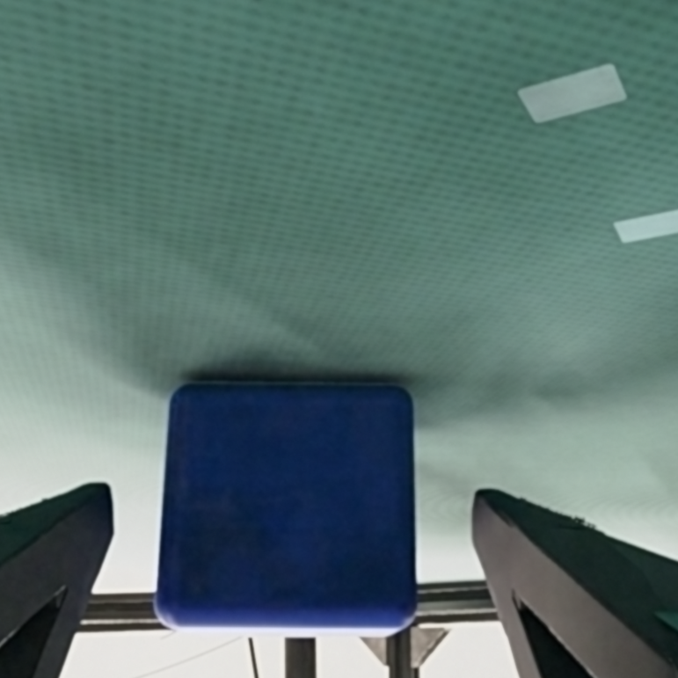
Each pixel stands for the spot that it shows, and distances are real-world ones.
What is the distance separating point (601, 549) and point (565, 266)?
0.041m

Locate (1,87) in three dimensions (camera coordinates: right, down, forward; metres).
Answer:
(-0.028, -0.021, 0.075)

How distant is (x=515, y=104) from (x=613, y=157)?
1.4cm

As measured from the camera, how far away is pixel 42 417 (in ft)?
0.575

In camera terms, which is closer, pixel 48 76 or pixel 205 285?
pixel 48 76

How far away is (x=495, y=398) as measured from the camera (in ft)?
0.530

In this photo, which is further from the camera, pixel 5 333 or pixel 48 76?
pixel 5 333

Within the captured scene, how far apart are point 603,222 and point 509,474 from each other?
0.139 m

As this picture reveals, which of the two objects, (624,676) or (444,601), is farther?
(444,601)

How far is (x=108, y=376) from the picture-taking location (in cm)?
15.0

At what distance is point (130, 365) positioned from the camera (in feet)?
0.475

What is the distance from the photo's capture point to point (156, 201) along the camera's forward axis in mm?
94

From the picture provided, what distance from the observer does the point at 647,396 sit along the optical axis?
16.0cm

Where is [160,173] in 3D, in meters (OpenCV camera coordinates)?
(-0.017, -0.016, 0.088)

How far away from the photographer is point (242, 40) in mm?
69

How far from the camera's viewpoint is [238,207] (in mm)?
95

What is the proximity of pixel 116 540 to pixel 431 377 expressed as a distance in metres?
0.235

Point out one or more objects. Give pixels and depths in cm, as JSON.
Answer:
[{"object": "blue block", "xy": [331, 480], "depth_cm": 14.2}]
